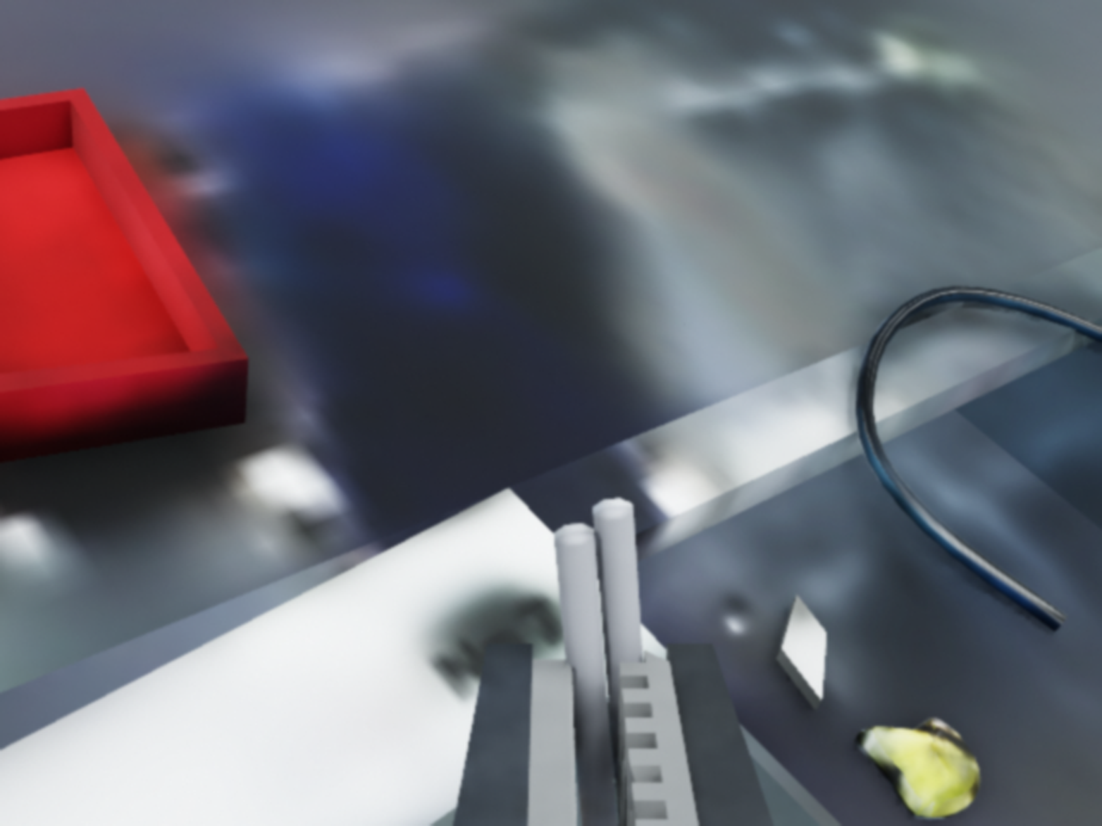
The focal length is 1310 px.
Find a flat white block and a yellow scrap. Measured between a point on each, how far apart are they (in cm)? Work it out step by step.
Flat white block: at (804, 632), depth ≈ 46.3 cm
Yellow scrap: at (930, 747), depth ≈ 43.3 cm
Offset across the image ≈ 4.9 cm
Depth offset = 46.3 − 43.3 = 3.0 cm
Straight-line distance = √(offset across the image² + depth offset²) = √(4.9² + 3.0²) = 5.7 cm
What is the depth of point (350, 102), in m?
0.674
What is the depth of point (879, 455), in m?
0.532
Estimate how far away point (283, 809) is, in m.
0.199
